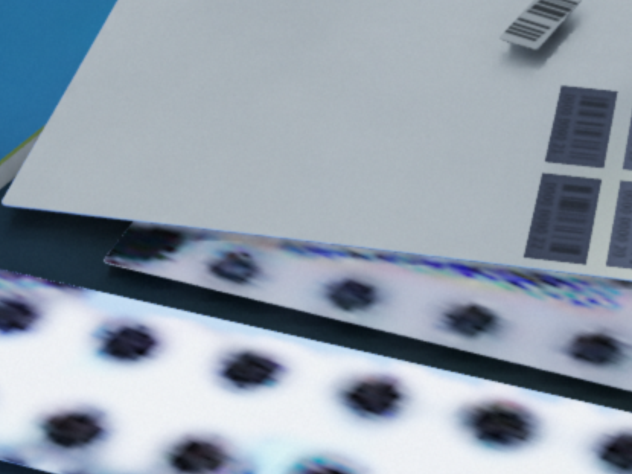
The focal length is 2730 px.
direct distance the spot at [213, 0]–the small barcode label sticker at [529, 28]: 2.0 inches
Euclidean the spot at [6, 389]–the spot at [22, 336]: 0.4 inches
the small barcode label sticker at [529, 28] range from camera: 16.6 inches
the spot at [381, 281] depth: 14.7 inches
